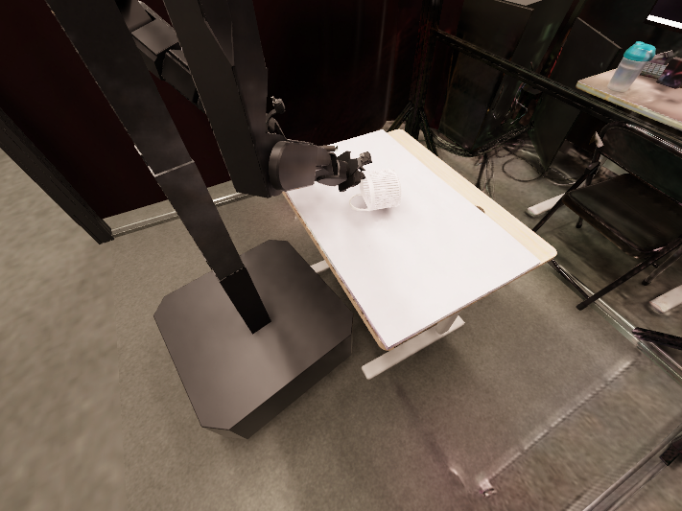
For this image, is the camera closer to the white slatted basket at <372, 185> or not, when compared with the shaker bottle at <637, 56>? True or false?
true

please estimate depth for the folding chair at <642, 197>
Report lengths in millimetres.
Roughly 1237 millimetres.

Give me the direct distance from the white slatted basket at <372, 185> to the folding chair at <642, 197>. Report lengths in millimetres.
1280 millimetres

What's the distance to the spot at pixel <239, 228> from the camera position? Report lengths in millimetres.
Depth: 1777 millimetres.

